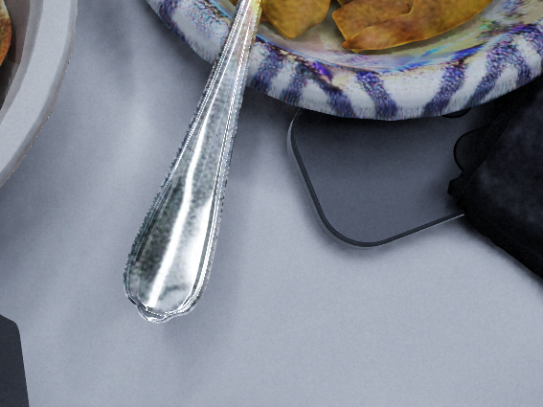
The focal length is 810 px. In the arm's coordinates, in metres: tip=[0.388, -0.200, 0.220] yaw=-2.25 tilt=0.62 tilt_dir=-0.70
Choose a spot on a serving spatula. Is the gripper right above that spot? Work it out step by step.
Serving spatula: pixel (162, 283)
Where the gripper would land: (248, 350)
Gap right in the picture ≈ -0.020 m
Gap up in the picture ≈ 0.016 m
Picture right, in the arm's axes = (cos(yaw), sin(yaw)) = (cos(-2.25), sin(-2.25)) = (-0.628, -0.778)
Picture up, in the arm's axes = (-sin(yaw), cos(yaw)) = (0.778, -0.628)
Move = gap right * picture right + gap up * picture up = -0.020 * (-0.628, -0.778) + 0.016 * (0.778, -0.628) = (0.025, 0.006) m
Target = tip + move = (0.388, -0.200) + (0.025, 0.006) = (0.413, -0.194) m
Length of the move = sqrt(0.025^2 + 0.006^2) = 0.026 m
Lined up (within 0.02 m)? 0.026 >= 0.02, so no
